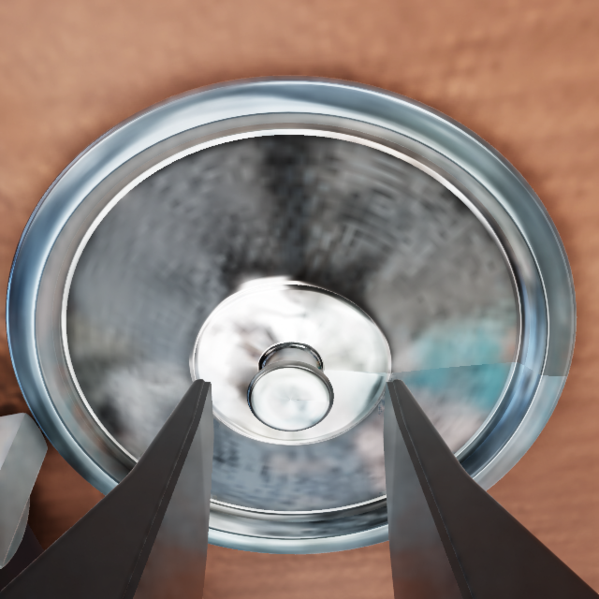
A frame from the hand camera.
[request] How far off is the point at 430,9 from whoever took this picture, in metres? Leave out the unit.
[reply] 0.097
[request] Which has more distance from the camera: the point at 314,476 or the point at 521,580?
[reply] point at 314,476
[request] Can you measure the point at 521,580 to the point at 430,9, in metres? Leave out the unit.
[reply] 0.075
